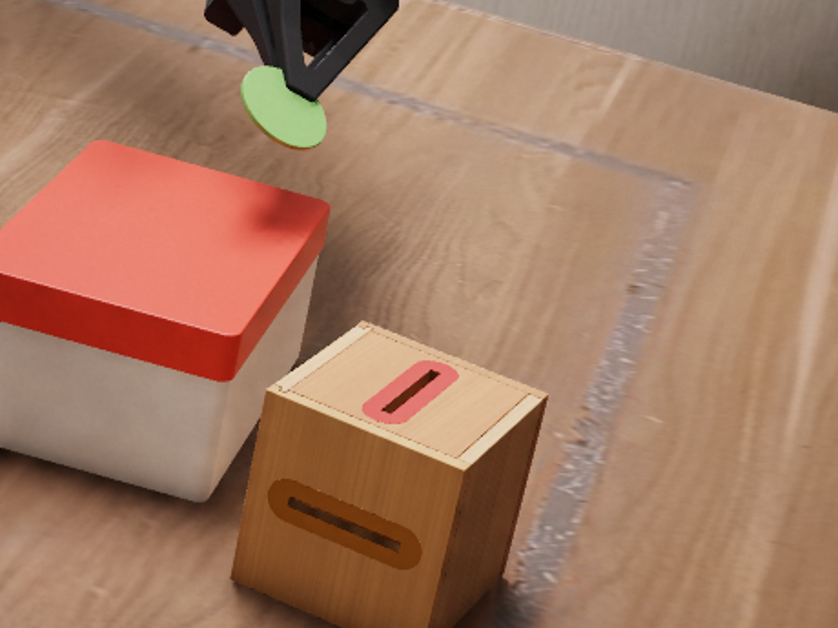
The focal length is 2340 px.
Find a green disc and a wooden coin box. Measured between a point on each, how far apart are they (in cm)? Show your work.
Green disc: pixel (296, 121), depth ≈ 103.2 cm
Wooden coin box: pixel (381, 415), depth ≈ 89.0 cm
Gap in the image plane ≈ 13.6 cm
Depth gap = 103.2 − 89.0 = 14.2 cm
Straight-line distance = √(gap in the image plane² + depth gap²) = √(13.6² + 14.2²) = 19.7 cm
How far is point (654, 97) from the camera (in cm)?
155.6
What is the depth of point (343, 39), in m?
1.067
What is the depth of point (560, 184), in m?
1.379
